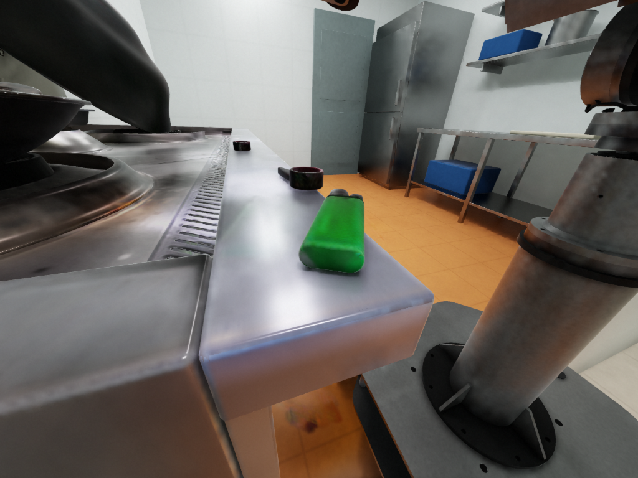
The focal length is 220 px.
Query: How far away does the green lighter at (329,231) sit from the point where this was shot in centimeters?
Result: 9
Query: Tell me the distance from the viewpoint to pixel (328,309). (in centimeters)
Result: 7
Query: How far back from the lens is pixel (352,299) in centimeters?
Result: 7
